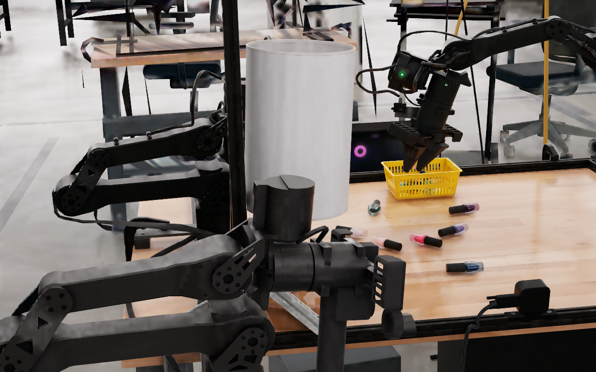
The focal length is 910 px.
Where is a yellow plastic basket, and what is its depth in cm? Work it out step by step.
Pixel: (448, 189)
Edge pixels: (386, 180), (459, 175)
Span in pixels = sqrt((459 - 386)^2 + (180 - 175)^2) = 73 px
Physical span ≈ 15.9 cm
Depth = focal length * physical span / span in pixels = 910 * 15.9 / 73 = 198.2 cm
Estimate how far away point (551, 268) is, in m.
1.54
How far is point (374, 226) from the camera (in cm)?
177.4
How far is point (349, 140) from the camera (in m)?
1.31
